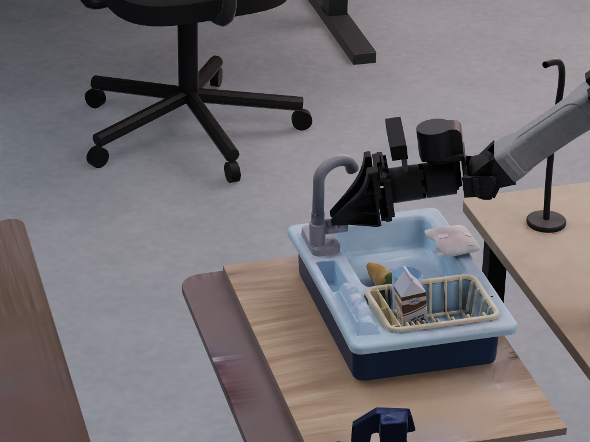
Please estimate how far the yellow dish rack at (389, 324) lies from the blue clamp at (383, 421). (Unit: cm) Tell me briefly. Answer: They're about 23 cm apart.
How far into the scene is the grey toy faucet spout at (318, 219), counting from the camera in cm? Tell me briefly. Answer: Somewhere near 313 cm.
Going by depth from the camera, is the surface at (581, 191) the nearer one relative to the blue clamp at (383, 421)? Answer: no
